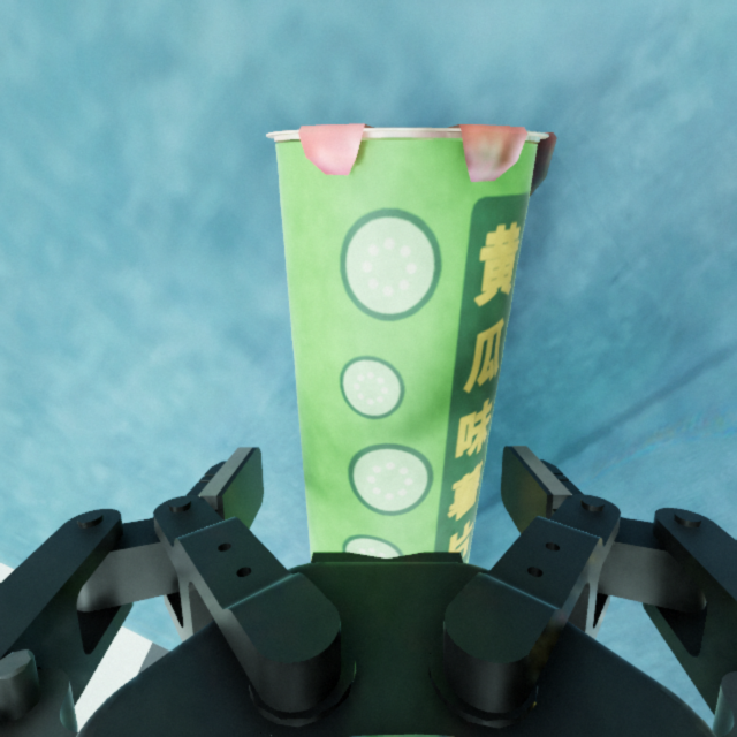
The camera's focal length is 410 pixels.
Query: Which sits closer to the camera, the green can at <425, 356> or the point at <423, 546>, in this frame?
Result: the green can at <425, 356>
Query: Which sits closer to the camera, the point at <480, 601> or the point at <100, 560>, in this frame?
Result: the point at <480, 601>
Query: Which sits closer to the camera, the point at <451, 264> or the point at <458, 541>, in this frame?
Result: the point at <451, 264>
